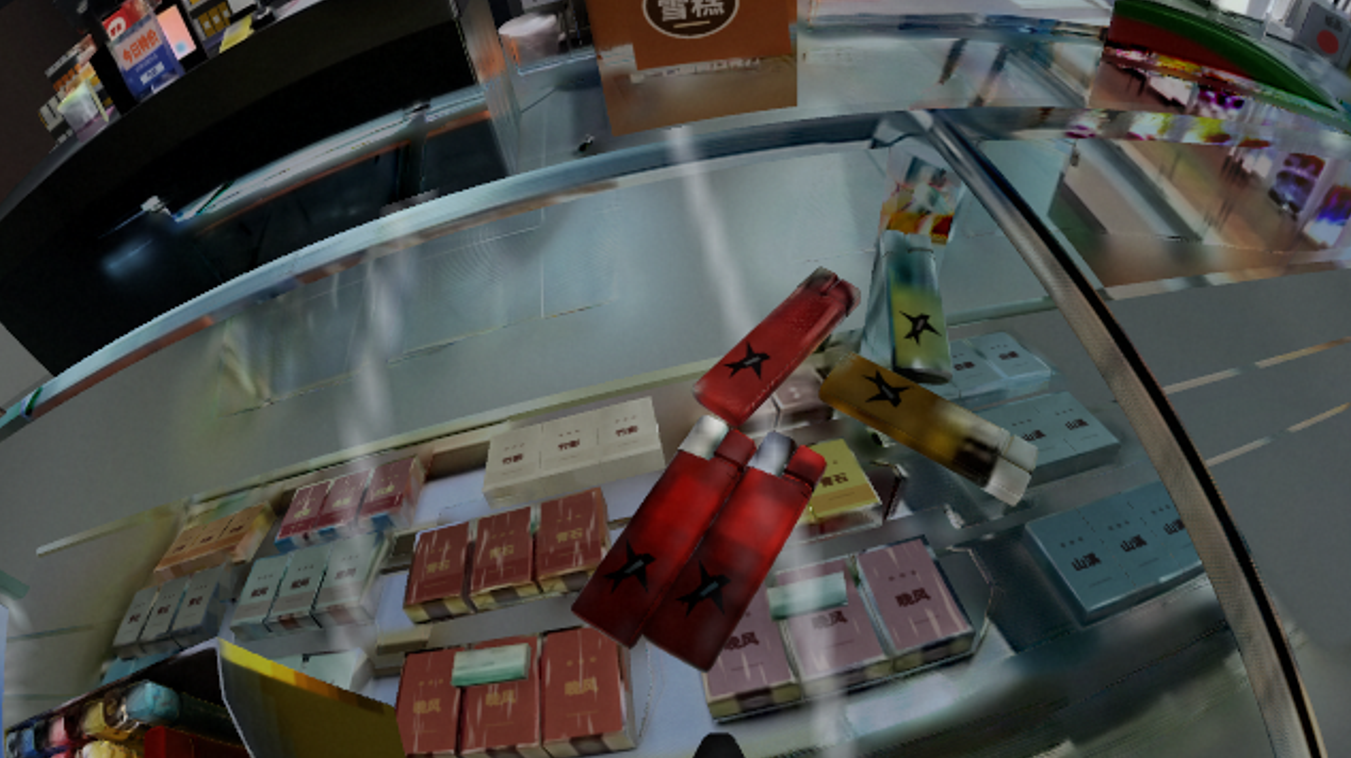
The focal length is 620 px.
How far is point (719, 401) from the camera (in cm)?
21.6
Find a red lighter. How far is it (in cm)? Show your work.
Position in the image: (719, 588)
Endpoints: (705, 531), (768, 569)
Span in pixels = √((768 - 705)² + (569 - 531)²) = 74 px
Actual span ≈ 2.3 cm
Distance = focal length · actual span / span in pixels = 620 · 2.3 / 74 = 19.3 cm
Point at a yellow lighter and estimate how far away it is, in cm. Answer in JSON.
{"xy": [987, 469], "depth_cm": 19.6}
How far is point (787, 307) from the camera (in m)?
0.24
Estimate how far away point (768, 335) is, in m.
0.23
